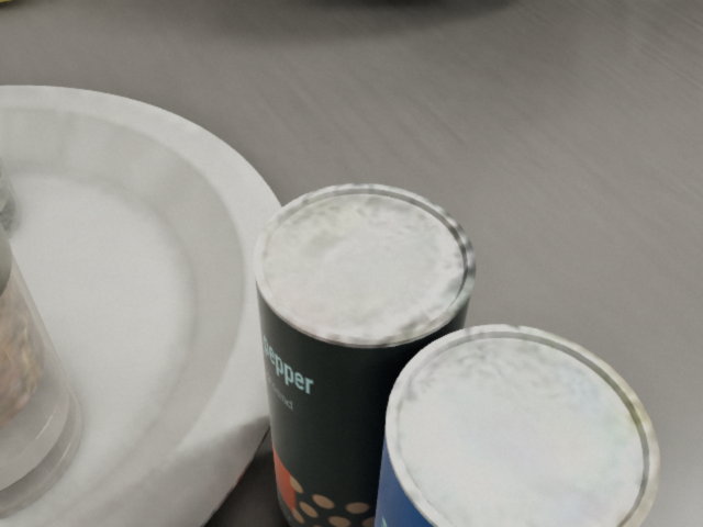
Input: Identify whichever of the spot at pixel 229,234 and the spot at pixel 290,55 lies farther from the camera.
Output: spot at pixel 290,55
Input: depth of the spot at pixel 529,97
Answer in m. Just the number.
Output: 0.327
Input: Less than 0.65 metres between the lens and the spot at pixel 70,145?
Output: Yes
Input: Find the difference in distance from the camera, the spot at pixel 501,160 versus the spot at pixel 677,338. Answer in m. Just the number.
Output: 0.060
Input: What's the z-distance of the spot at pixel 245,164 from the camera? Answer in m. Just the number.
Output: 0.263
Input: The spot at pixel 245,164 and the spot at pixel 529,97: distance? Answer in m. Just the number.
Output: 0.139
